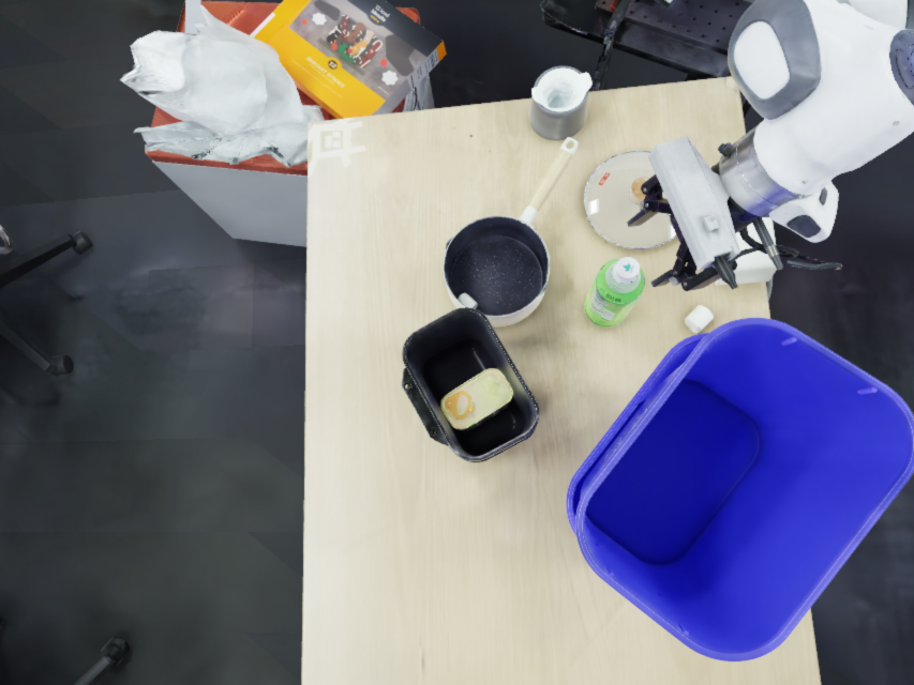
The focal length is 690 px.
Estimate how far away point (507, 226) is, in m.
1.114
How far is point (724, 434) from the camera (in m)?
0.902
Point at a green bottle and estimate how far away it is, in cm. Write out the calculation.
Position in the image: (599, 306)
Opposite edges: (592, 283), (634, 304)
Apparent size = sqrt((634 - 592)^2 + (304 - 283)^2) = 47 px
Real size: about 6.4 cm
Depth = focal length * real size / apparent size = 690 * 6.4 / 47 = 94.0 cm
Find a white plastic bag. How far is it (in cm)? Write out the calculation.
Position in the image: (218, 107)
Opposite edges: (185, 156), (259, 40)
Apparent size = sqrt((259 - 185)^2 + (156 - 40)^2) = 138 px
Real size: about 28.1 cm
Depth = focal length * real size / apparent size = 690 * 28.1 / 138 = 140.5 cm
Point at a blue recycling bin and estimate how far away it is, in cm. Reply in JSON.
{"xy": [707, 447], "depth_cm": 90.4}
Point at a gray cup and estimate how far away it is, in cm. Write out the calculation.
Position in the image: (560, 131)
Opposite edges: (529, 120), (587, 114)
Apparent size = sqrt((587 - 529)^2 + (120 - 114)^2) = 58 px
Real size: about 9.4 cm
Depth = focal length * real size / apparent size = 690 * 9.4 / 58 = 111.8 cm
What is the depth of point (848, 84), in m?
0.578
